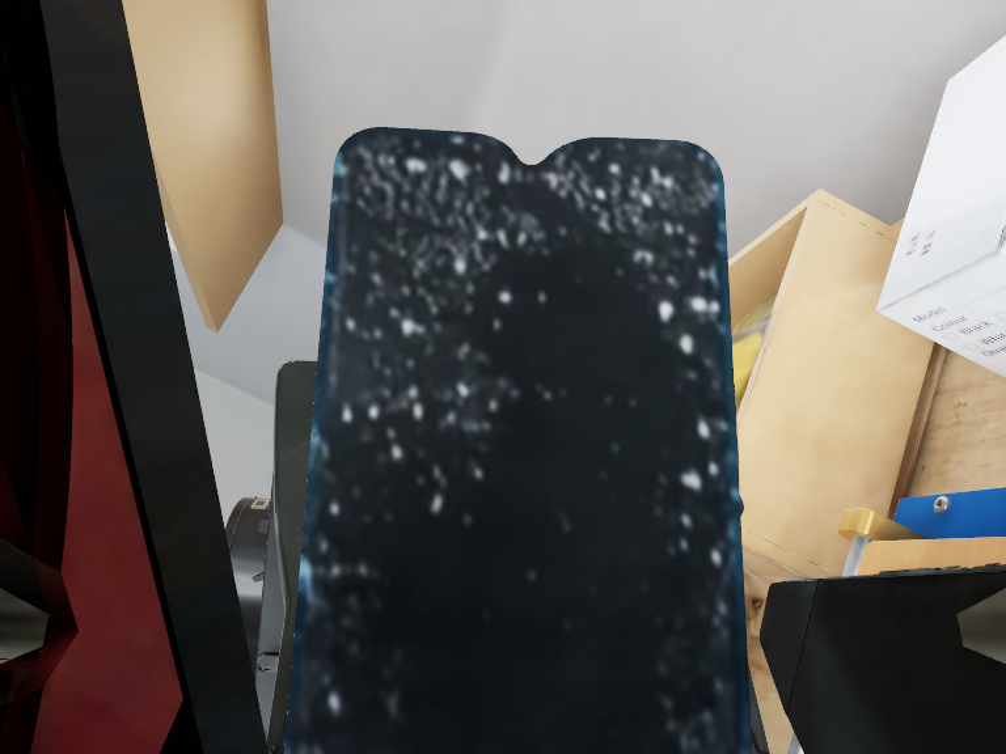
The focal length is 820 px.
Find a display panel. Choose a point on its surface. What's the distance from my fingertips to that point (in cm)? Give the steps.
Where the fingertips would meet: pixel (489, 571), depth: about 12.4 cm
Display panel: pixel (597, 376), depth: about 14.3 cm
Ahead = object depth - fingertip depth = 14.3 - 12.4 = 1.9 cm
Right of the fingertips: about 1.9 cm
Down from the fingertips: about -2.9 cm
Total distance = sqrt(ahead^2 + right^2 + down^2) = sqrt(1.9^2 + 1.9^2 + (-2.9)^2) = 4.0 cm
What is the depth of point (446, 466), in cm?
13.9
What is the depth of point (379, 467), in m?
0.138
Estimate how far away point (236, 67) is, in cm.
87.5
